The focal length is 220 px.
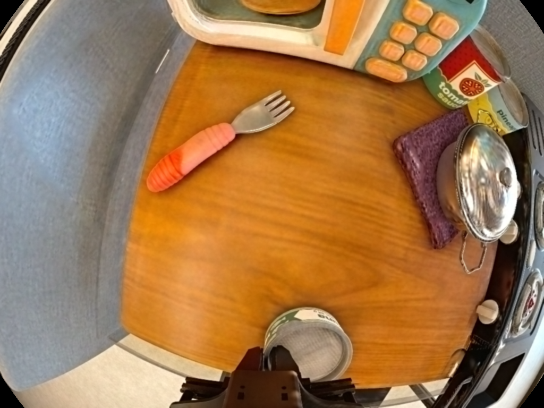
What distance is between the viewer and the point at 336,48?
5.18 inches

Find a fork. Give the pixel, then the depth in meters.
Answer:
[181,159], 0.150 meters

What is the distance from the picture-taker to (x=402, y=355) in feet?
0.52

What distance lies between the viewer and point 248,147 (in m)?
0.17

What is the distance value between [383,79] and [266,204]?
6.47 inches

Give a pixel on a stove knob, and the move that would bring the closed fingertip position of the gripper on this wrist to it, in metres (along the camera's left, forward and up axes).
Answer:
(489,309), offset (-0.240, 0.001, -0.003)

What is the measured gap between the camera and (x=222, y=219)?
0.543ft

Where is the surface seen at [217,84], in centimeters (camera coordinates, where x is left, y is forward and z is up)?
(4.9, 17.2, 10.6)

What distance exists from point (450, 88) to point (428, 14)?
103 millimetres

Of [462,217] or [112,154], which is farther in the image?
[112,154]

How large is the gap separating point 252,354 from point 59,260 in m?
0.22

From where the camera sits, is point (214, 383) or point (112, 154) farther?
point (112, 154)

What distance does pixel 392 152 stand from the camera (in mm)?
167

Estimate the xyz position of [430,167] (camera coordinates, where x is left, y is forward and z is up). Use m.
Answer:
(-0.139, 0.157, 0.032)

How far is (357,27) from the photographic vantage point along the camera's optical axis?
0.386 feet

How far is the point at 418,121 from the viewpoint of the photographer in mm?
169

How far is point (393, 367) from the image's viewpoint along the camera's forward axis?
0.16 metres

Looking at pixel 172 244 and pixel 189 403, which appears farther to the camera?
pixel 172 244

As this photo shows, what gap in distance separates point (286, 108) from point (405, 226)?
0.14m

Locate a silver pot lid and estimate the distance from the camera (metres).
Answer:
(493,179), 0.107 metres
